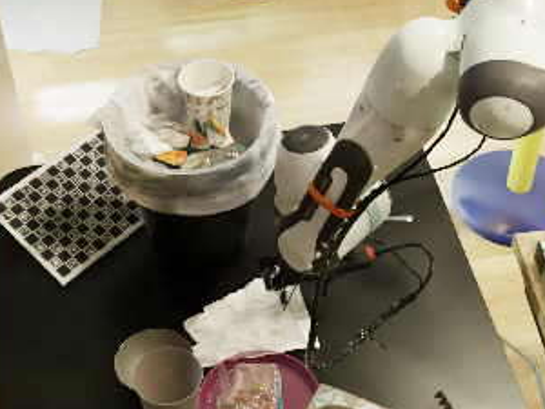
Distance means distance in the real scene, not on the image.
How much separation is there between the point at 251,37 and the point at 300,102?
34.6cm

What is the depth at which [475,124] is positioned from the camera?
1.246 m

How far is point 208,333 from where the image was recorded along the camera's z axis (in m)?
1.800

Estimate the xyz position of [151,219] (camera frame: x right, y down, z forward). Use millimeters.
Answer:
(-196, 24, 1825)

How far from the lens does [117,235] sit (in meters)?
1.952

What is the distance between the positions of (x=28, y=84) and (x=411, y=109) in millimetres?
2270

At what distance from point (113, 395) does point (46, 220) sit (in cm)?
36.7

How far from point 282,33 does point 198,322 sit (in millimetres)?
1877

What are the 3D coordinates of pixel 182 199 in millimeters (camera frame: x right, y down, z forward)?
(-137, -8, 1709)

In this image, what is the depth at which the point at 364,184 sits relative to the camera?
55.57 inches

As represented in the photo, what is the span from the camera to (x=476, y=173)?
305.0 centimetres

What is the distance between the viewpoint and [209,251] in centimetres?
186.4

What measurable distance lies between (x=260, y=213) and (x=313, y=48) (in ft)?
5.193

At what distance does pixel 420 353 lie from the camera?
1.779 metres

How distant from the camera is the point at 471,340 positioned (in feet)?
5.889

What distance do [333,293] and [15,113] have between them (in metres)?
1.165

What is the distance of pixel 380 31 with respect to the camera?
3.544 meters

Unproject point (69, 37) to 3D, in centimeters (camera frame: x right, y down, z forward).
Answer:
(-63.5, -52.3, 354.4)
